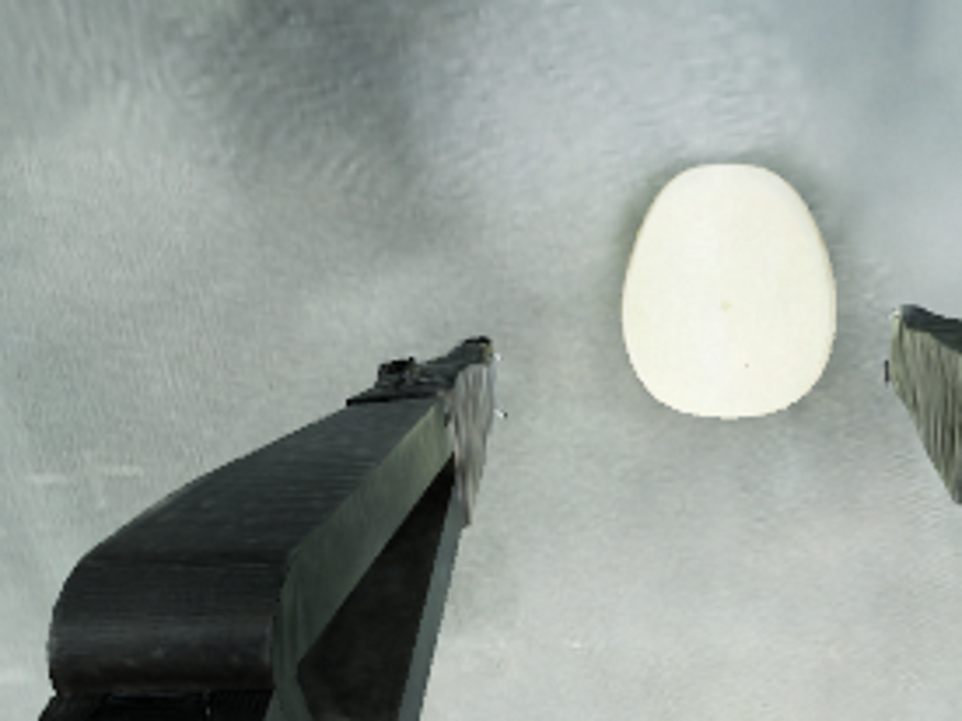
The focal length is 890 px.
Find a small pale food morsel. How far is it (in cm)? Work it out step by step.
Pixel: (711, 274)
Edge pixels: (622, 290), (836, 290)
Size in the image = 836 - 622 = 214 px
Actual size ≈ 3.6 cm
Depth = focal length * actual size / size in the image = 890 * 3.6 / 214 = 15.0 cm
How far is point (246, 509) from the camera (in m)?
0.087
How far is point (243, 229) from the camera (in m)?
0.165
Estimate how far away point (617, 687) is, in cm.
20.0
